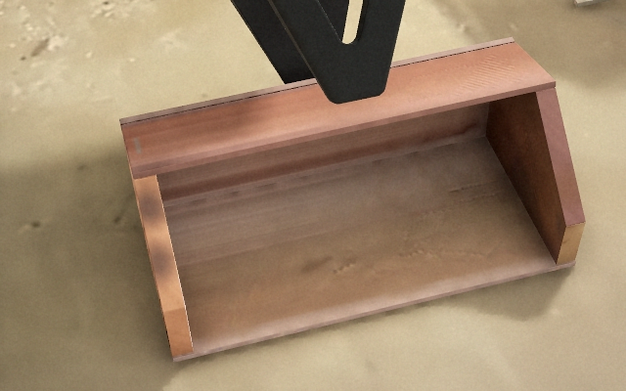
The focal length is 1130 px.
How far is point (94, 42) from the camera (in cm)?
42.4
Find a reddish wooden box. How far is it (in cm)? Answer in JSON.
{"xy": [304, 168], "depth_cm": 36.5}
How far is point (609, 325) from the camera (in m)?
0.327
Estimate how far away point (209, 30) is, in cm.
42.6
